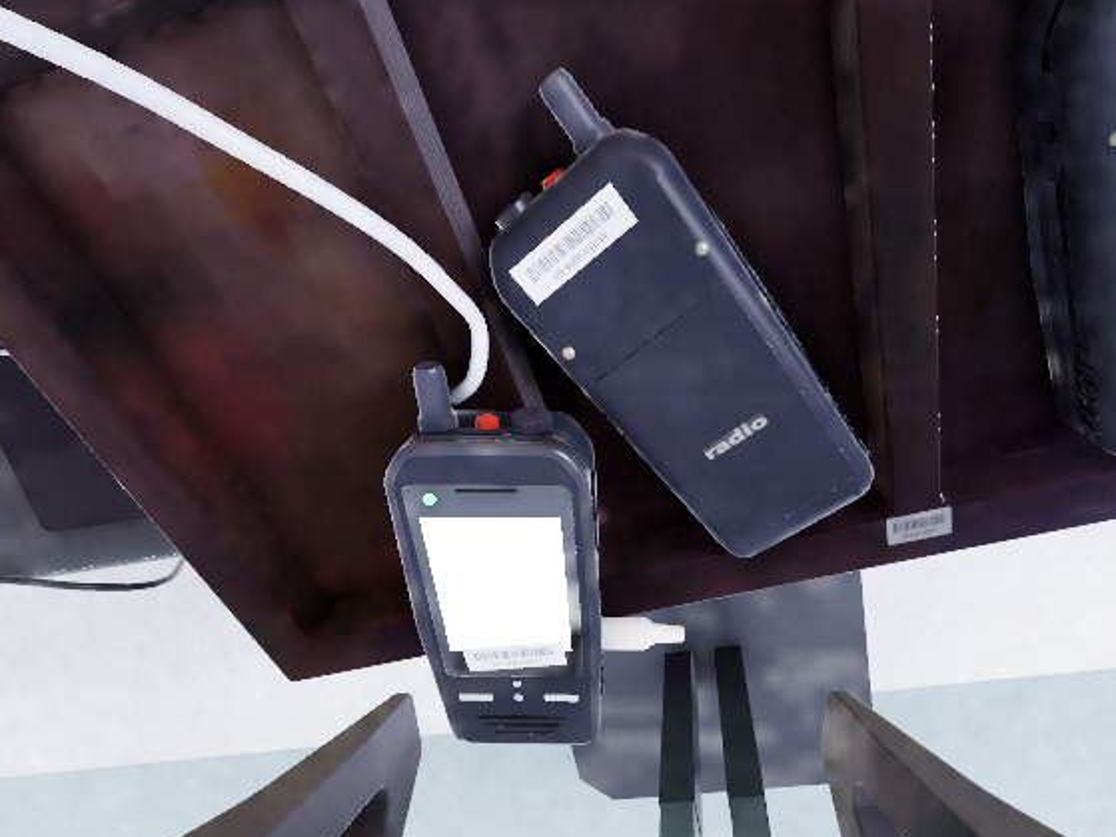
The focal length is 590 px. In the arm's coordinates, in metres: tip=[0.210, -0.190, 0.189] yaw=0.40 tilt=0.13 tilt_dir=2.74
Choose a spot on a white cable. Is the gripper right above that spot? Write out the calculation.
White cable: pixel (42, 44)
Going straight down, the gripper lands at: (651, 502)
Error right in the picture: about -0.086 m
Error up in the picture: about 0.110 m
Picture right, in the arm's axes = (cos(yaw), sin(yaw)) = (cos(0.40), sin(0.40)) = (0.921, 0.389)
Picture up, in the arm's axes = (-sin(yaw), cos(yaw)) = (-0.389, 0.921)
Move = error right * picture right + error up * picture up = -0.086 * (0.921, 0.389) + 0.110 * (-0.389, 0.921) = (-0.122, 0.068) m
Target = tip + move = (0.210, -0.190) + (-0.122, 0.068) = (0.088, -0.122) m
Length of the move = sqrt((-0.122)^2 + 0.068^2) = 0.140 m
Lined up (within 0.02 m)? 0.140 >= 0.02, so no
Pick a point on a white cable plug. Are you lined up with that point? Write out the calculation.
White cable plug: pixel (627, 638)
Going straight down, the gripper lands at: (651, 502)
Error right in the picture: about -0.006 m
Error up in the picture: about -0.034 m
Picture right, in the arm's axes = (cos(yaw), sin(yaw)) = (cos(0.40), sin(0.40)) = (0.921, 0.389)
Picture up, in the arm's axes = (-sin(yaw), cos(yaw)) = (-0.389, 0.921)
Move = error right * picture right + error up * picture up = -0.006 * (0.921, 0.389) + (-0.034) * (-0.389, 0.921) = (0.008, -0.034) m
Target = tip + move = (0.210, -0.190) + (0.008, -0.034) = (0.218, -0.224) m
Length of the move = sqrt(0.008^2 + (-0.034)^2) = 0.035 m
Lined up (within 0.02 m)? 0.035 >= 0.02, so no
